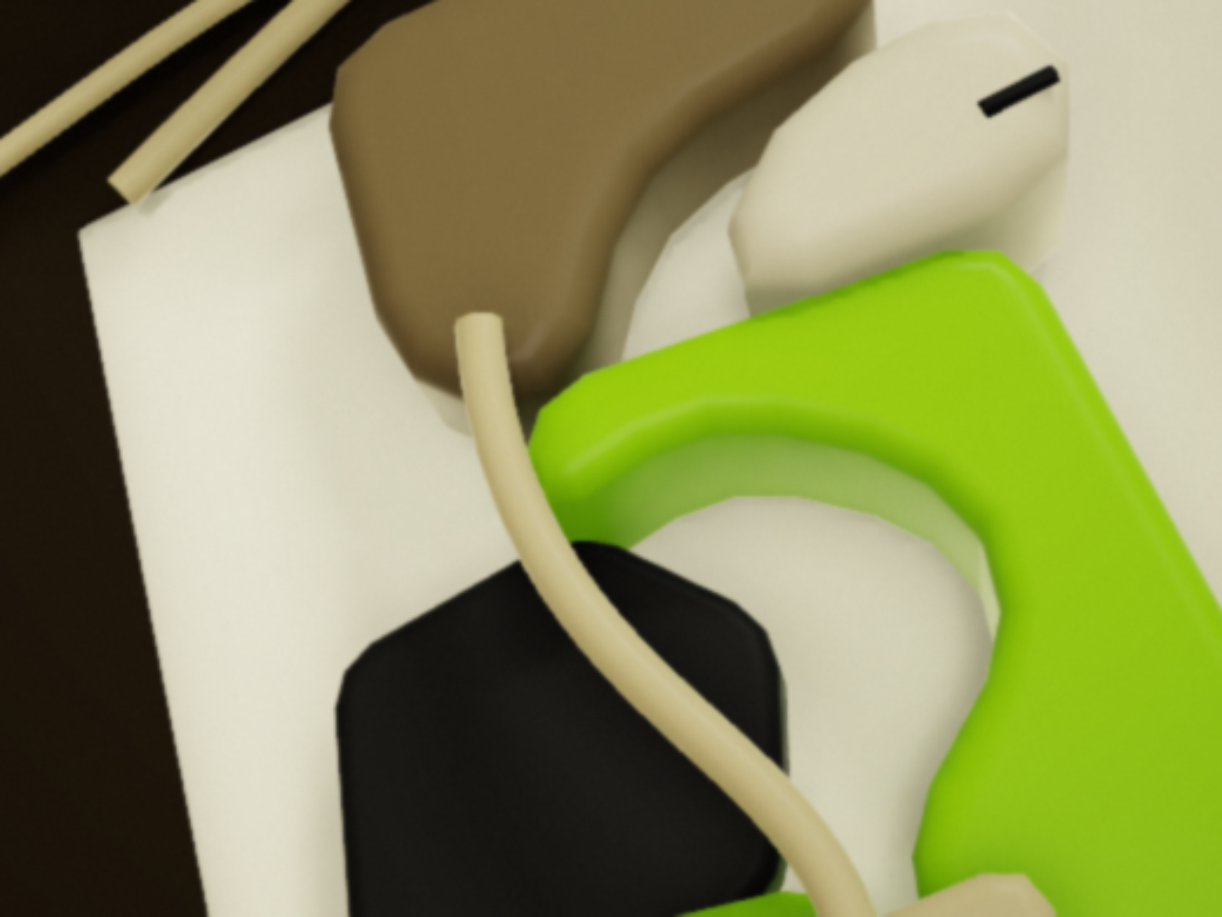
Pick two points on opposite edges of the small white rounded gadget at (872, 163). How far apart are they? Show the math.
Real size ≈ 2.7 cm
Opposite edges: (747, 184), (1069, 132)
Size in pixels = √((1069 - 747)² + (184 - 132)²) = 326 px
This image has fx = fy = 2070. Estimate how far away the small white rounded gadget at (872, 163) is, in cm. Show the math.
Depth = focal length × real size / size in pixels = 2070 × 2.7 / 326 = 17.1 cm
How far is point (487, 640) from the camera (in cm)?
17.7
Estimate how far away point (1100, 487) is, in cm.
16.0
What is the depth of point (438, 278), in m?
0.181
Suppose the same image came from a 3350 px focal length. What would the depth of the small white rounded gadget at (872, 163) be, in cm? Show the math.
Depth = focal length × real size / size in pixels = 3350 × 2.7 / 326 = 27.7 cm
